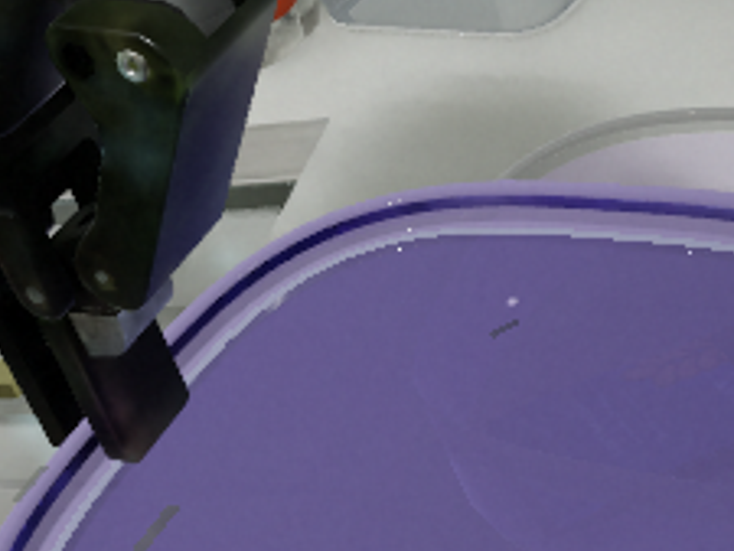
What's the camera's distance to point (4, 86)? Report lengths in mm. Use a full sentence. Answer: The distance between the lens and point (4, 86) is 215 mm.
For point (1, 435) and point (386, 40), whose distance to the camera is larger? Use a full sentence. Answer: Between point (386, 40) and point (1, 435), the one that lies farther from the camera is point (1, 435).
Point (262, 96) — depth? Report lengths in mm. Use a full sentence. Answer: From the lens, point (262, 96) is about 638 mm away.
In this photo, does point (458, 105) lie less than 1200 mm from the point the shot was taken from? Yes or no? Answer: Yes.
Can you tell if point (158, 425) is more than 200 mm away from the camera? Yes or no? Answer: Yes.
